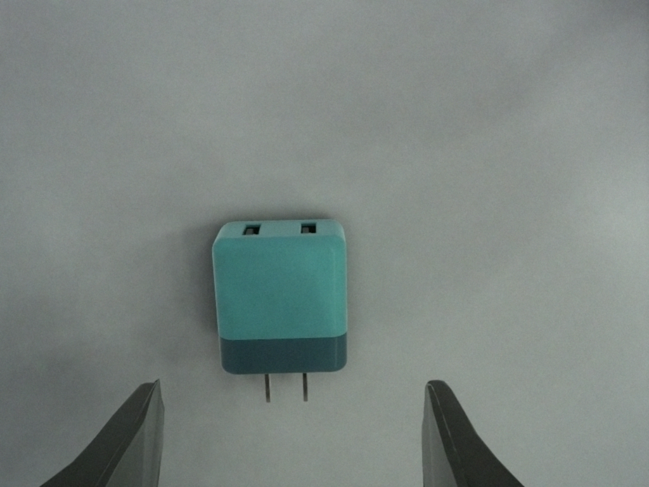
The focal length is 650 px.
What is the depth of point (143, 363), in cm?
23.4
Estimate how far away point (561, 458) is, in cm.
24.9
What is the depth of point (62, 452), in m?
0.245
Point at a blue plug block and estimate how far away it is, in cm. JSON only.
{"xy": [264, 276], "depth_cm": 19.7}
